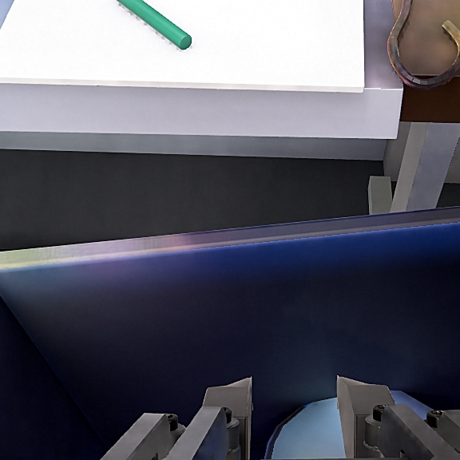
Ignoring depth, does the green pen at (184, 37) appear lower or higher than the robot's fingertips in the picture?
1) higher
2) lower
1) higher
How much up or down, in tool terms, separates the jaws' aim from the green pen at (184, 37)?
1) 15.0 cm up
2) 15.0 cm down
1) 15.0 cm up
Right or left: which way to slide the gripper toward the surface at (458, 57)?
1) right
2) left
1) right
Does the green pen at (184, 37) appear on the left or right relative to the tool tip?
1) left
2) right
1) left
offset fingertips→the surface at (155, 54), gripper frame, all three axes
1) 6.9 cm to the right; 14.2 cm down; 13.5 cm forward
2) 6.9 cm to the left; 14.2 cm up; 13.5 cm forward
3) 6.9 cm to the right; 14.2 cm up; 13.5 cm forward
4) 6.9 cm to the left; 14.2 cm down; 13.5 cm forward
2) 6.9 cm to the left; 14.2 cm up; 13.5 cm forward
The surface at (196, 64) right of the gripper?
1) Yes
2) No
2) No
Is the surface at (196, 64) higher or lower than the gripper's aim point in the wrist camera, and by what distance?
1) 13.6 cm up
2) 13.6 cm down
1) 13.6 cm up
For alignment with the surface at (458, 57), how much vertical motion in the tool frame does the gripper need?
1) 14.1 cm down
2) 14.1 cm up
2) 14.1 cm up
